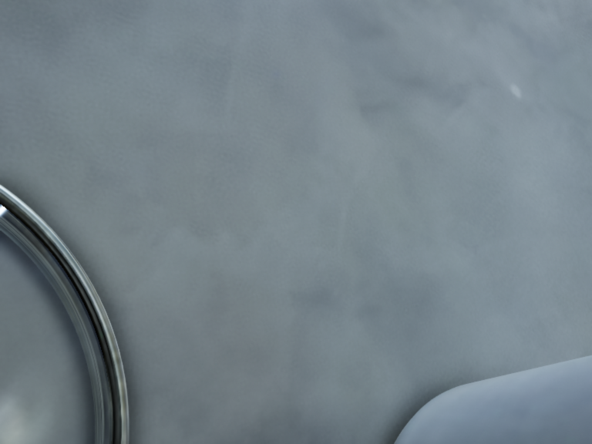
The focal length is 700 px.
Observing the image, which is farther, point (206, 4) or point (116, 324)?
point (206, 4)

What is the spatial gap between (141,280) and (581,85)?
0.967ft

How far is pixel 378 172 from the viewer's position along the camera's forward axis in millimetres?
302

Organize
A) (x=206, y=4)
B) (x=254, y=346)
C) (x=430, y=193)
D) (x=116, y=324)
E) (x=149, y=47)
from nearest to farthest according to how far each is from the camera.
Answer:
1. (x=116, y=324)
2. (x=254, y=346)
3. (x=149, y=47)
4. (x=206, y=4)
5. (x=430, y=193)

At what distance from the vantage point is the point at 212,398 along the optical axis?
0.756 feet

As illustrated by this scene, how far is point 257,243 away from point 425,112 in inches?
4.71

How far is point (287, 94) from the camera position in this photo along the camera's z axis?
292mm

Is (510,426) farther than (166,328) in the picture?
No

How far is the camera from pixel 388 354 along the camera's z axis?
0.27 meters

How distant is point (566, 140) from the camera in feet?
1.24

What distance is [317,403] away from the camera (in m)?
0.25

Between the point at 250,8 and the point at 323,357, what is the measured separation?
0.494ft

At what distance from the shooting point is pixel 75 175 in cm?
23.4

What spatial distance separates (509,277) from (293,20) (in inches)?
6.00

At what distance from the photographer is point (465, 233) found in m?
0.32

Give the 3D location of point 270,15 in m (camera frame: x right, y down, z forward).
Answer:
(-0.011, -0.090, 0.303)

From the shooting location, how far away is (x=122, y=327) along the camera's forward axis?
8.82 inches

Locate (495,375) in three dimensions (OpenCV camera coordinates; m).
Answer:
(0.084, 0.065, 0.295)

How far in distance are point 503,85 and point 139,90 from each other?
0.20m

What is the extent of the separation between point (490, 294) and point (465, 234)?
0.095 feet

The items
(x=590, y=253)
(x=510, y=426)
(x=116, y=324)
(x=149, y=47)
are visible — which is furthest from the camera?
(x=590, y=253)

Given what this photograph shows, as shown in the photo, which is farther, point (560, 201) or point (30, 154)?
point (560, 201)

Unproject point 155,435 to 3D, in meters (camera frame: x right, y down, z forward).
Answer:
(-0.044, 0.067, 0.217)
